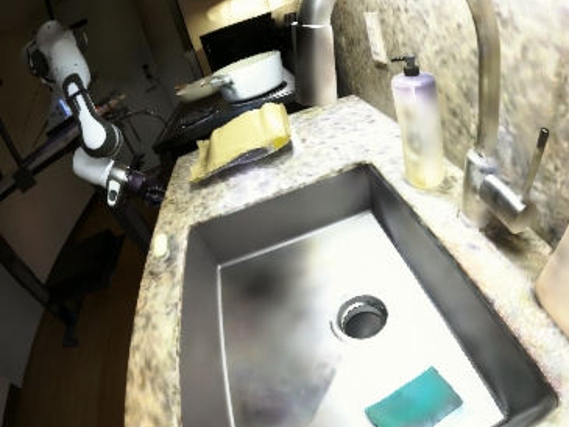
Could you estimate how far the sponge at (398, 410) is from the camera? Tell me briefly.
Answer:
Maybe 30.3 cm.
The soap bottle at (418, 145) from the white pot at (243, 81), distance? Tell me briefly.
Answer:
About 63.8 cm apart.
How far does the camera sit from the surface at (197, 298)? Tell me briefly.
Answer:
The camera is 49.5 cm from the surface at (197, 298).
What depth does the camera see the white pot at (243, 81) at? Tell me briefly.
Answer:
83.6 cm, roughly.
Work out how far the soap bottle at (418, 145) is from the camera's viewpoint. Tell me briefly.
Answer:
Around 38.3 cm.
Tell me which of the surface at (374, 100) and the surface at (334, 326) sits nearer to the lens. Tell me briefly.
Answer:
the surface at (334, 326)
